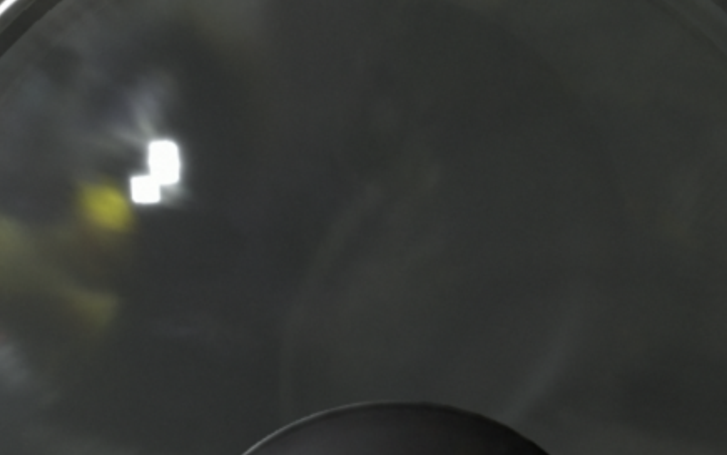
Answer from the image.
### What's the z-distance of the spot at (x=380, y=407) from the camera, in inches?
Approximately 3.2 inches

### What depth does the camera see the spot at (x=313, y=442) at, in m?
Approximately 0.080 meters

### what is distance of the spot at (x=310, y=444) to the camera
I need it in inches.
Approximately 3.1 inches

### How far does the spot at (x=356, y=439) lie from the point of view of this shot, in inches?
Approximately 3.1 inches

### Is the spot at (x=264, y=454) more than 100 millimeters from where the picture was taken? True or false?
False

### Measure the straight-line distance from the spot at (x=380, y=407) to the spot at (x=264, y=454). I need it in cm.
Approximately 1.4 centimeters

